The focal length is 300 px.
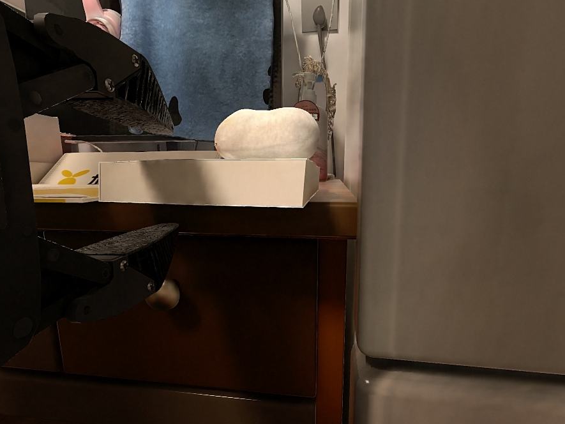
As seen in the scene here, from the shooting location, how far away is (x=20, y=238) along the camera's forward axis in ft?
0.225

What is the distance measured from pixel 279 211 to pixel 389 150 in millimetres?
81

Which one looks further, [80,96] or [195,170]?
[195,170]

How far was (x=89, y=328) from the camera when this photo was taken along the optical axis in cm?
26.4

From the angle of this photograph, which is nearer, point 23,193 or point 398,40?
point 23,193

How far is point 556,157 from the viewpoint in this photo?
0.464ft

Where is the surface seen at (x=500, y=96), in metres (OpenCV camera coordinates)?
(0.105, -0.055, 0.143)

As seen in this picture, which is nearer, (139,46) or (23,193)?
(23,193)

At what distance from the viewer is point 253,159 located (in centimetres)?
15.8

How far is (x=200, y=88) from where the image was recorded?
0.632 meters

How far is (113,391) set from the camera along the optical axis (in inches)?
10.52

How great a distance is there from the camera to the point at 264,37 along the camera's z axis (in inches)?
24.07

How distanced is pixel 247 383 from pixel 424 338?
0.155 m

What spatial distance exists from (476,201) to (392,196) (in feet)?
0.138

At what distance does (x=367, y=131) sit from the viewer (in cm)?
15.9

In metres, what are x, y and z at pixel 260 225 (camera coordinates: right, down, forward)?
(-0.015, 0.010, 0.207)

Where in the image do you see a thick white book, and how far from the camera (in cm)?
(272, 181), 15.8 cm

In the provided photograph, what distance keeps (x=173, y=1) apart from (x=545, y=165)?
69.9 cm
